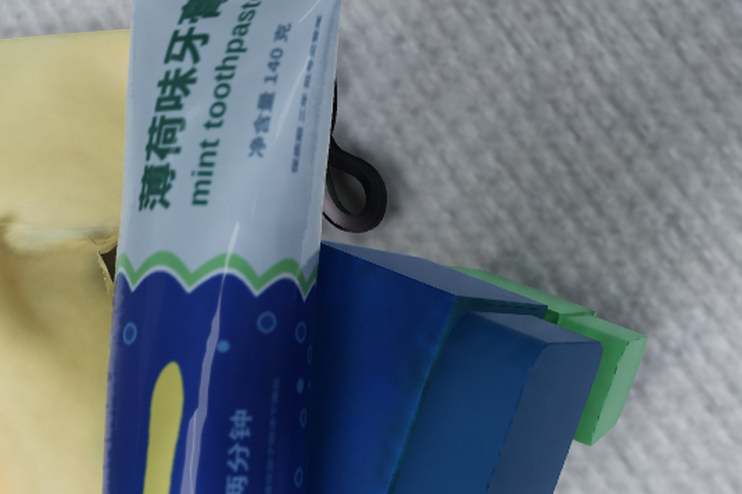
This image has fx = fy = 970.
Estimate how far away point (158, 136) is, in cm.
18.1
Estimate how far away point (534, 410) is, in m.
0.20
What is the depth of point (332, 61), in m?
0.18
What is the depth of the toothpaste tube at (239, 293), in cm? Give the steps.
True size ≈ 3.8 cm
Opposite edges: (114, 283), (314, 300)
Size in the image = √((314 − 114)² + (300 − 283)²) = 201 px
Depth = focal length × true size / size in the image = 970 × 3.8 / 201 = 18.3 cm
